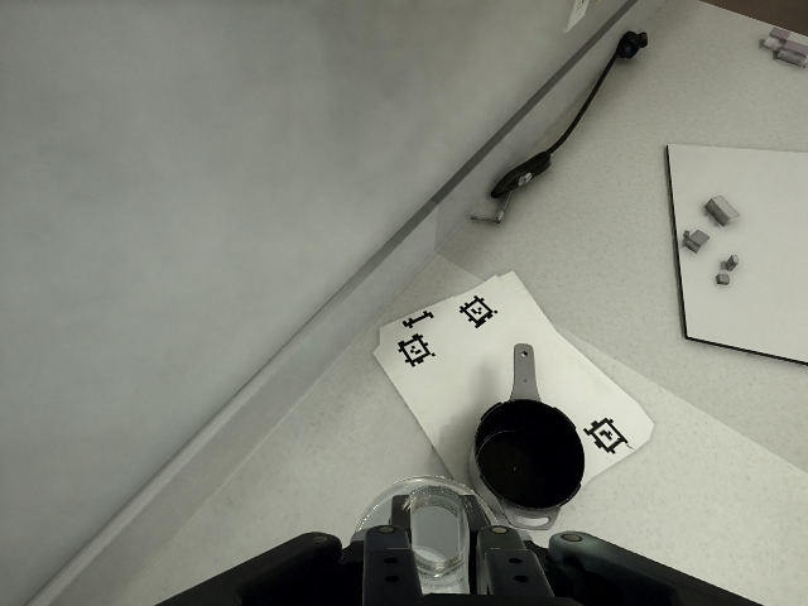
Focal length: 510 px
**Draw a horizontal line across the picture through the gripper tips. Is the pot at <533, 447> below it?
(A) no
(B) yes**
A

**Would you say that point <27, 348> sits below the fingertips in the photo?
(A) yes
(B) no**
B

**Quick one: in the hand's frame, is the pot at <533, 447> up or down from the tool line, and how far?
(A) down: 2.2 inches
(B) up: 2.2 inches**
A

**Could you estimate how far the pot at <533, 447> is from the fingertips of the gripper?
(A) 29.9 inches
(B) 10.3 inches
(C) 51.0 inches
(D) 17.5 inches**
D

